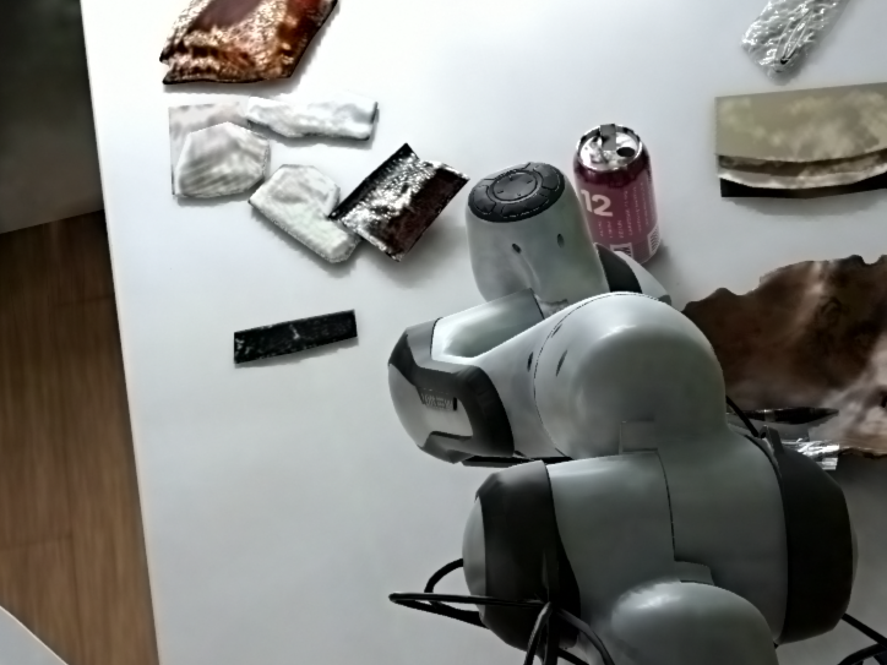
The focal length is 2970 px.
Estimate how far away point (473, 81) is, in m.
2.769
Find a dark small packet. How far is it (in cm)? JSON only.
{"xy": [400, 202], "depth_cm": 263.6}
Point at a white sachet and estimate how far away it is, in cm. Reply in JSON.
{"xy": [342, 113], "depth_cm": 276.5}
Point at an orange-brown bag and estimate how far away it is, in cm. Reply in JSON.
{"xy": [266, 39], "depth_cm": 283.4}
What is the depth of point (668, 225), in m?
2.595
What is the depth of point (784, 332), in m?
2.447
